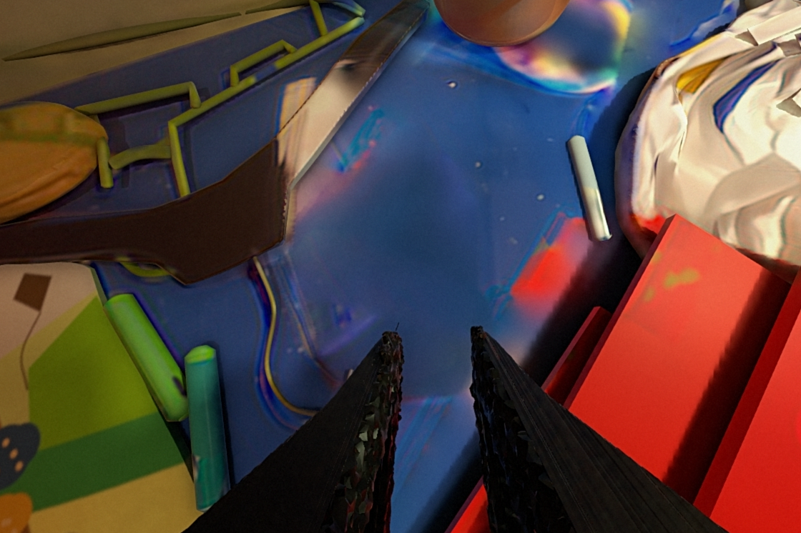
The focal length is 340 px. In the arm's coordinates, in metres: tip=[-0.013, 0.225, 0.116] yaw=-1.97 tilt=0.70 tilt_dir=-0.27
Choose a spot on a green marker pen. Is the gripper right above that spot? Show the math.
Green marker pen: at (161, 369)
Spot straight below the gripper: (451, 333)
Gap right in the image ≈ -0.153 m
Gap up in the image ≈ -0.013 m
Image right, in the arm's axes = (cos(yaw), sin(yaw)) = (cos(-1.97), sin(-1.97)) = (-0.389, -0.921)
Image up, in the arm's axes = (-sin(yaw), cos(yaw)) = (0.921, -0.389)
Move = gap right * image right + gap up * image up = -0.153 * (-0.389, -0.921) + (-0.013) * (0.921, -0.389) = (0.048, 0.146) m
New position = tip + move = (-0.013, 0.225) + (0.048, 0.146) = (0.035, 0.371) m
Distance to move = sqrt(0.048^2 + 0.146^2) = 0.154 m
Lined up (within 0.02 m)? 0.154 >= 0.02, so no
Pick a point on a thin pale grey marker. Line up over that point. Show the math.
Thin pale grey marker: at (588, 179)
Spot straight below the gripper: (451, 333)
Gap right in the image ≈ 0.081 m
Gap up in the image ≈ 0.081 m
Image right, in the arm's axes = (cos(yaw), sin(yaw)) = (cos(-1.97), sin(-1.97)) = (-0.389, -0.921)
Image up, in the arm's axes = (-sin(yaw), cos(yaw)) = (0.921, -0.389)
Move = gap right * image right + gap up * image up = 0.081 * (-0.389, -0.921) + 0.081 * (0.921, -0.389) = (0.043, -0.106) m
New position = tip + move = (-0.013, 0.225) + (0.043, -0.106) = (0.030, 0.119) m
Distance to move = sqrt(0.043^2 + (-0.106)^2) = 0.114 m
Lined up already (within 0.02 m)? 0.114 >= 0.02, so no
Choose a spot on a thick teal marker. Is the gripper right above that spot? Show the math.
Thick teal marker: at (205, 464)
Spot straight below the gripper: (451, 333)
Gap right in the image ≈ -0.119 m
Gap up in the image ≈ -0.056 m
Image right, in the arm's axes = (cos(yaw), sin(yaw)) = (cos(-1.97), sin(-1.97)) = (-0.389, -0.921)
Image up, in the arm's axes = (-sin(yaw), cos(yaw)) = (0.921, -0.389)
Move = gap right * image right + gap up * image up = -0.119 * (-0.389, -0.921) + (-0.056) * (0.921, -0.389) = (-0.005, 0.131) m
New position = tip + move = (-0.013, 0.225) + (-0.005, 0.131) = (-0.018, 0.356) m
Distance to move = sqrt((-0.005)^2 + 0.131^2) = 0.131 m
Lined up (within 0.02 m)? 0.131 >= 0.02, so no
